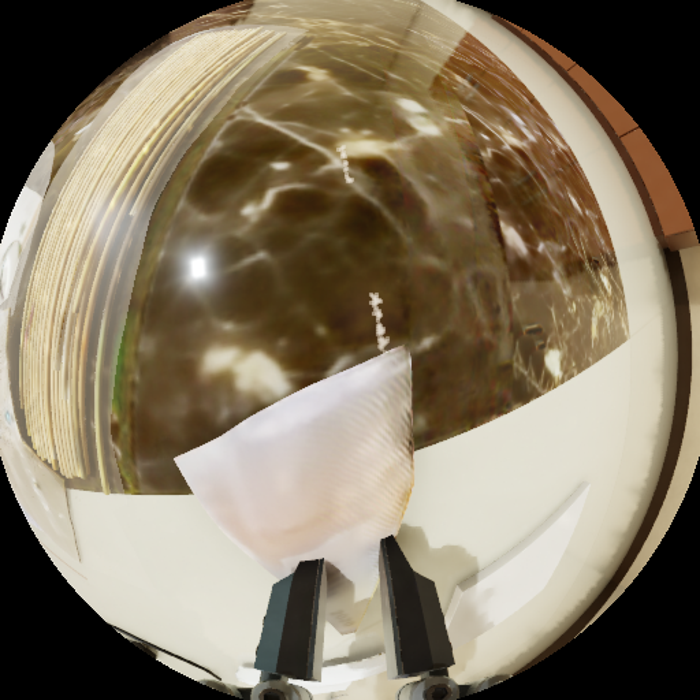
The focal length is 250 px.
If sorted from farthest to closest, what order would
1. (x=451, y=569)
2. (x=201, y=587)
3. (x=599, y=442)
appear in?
1. (x=599, y=442)
2. (x=451, y=569)
3. (x=201, y=587)

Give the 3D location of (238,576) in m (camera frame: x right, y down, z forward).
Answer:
(-0.049, 0.098, 0.070)

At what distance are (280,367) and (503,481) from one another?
4.68 inches

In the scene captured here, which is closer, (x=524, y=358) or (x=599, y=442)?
(x=524, y=358)

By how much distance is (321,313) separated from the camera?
80 millimetres

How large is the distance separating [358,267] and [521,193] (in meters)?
0.123

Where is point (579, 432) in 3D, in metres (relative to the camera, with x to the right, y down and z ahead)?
(0.159, 0.058, 0.117)

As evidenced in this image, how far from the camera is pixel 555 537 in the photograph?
0.107 m

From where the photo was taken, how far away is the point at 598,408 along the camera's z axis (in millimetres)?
125

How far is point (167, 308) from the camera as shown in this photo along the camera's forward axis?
69 millimetres

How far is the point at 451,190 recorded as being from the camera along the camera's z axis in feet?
0.307

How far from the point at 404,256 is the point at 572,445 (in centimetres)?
16.6

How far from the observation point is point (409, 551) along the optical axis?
87 millimetres

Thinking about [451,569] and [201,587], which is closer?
[201,587]

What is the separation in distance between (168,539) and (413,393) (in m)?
0.120

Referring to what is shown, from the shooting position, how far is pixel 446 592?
0.306 feet

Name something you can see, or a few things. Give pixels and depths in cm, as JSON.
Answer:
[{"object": "pale pinkish paper", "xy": [264, 487], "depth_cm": 4.7}]

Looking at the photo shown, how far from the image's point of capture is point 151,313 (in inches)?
2.65
